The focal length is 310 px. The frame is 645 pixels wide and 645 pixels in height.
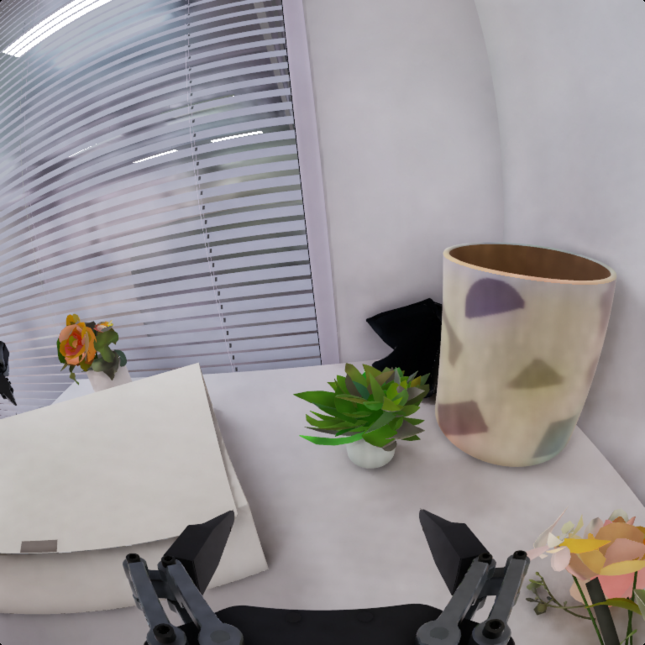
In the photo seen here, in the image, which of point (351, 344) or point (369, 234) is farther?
point (351, 344)

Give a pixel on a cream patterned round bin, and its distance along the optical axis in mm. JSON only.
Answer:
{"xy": [510, 410], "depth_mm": 231}

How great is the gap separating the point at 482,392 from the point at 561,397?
7.4 cm

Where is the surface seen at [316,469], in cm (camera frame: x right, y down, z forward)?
(-0.6, 14.8, 29.3)

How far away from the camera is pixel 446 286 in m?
0.275

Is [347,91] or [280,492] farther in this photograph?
[347,91]

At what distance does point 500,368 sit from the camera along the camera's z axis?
22.6 cm

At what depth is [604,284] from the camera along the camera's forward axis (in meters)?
0.171

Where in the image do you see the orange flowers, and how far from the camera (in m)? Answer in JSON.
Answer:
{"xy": [75, 338], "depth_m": 0.362}

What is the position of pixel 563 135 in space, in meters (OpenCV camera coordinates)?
(0.279, -0.217, 0.242)

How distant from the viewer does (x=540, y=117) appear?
0.268 m

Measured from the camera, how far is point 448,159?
38.7cm

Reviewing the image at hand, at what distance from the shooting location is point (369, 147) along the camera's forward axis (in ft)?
1.246

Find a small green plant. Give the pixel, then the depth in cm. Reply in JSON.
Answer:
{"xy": [361, 405], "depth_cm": 26.9}

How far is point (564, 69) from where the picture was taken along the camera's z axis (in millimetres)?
192

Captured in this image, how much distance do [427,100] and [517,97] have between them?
13.3cm

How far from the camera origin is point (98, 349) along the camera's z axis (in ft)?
1.224

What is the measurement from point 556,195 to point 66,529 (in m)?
0.582

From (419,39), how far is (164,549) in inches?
25.57

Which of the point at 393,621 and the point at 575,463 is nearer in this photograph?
the point at 393,621
